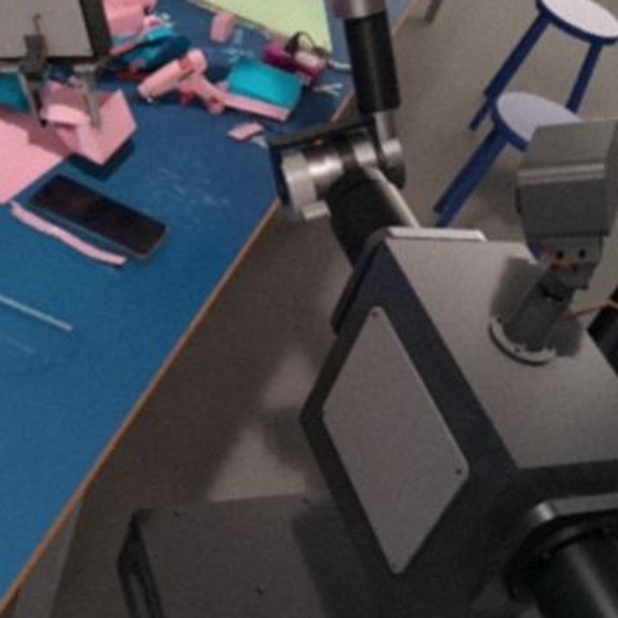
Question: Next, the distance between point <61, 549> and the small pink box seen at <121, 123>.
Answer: ~1.8 feet

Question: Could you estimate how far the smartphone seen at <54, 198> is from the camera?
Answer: ~4.1 feet

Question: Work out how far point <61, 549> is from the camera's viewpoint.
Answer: ~4.2 feet

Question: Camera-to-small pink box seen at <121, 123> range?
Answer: ~4.4 feet

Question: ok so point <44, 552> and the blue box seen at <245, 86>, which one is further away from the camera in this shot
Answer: the blue box seen at <245, 86>

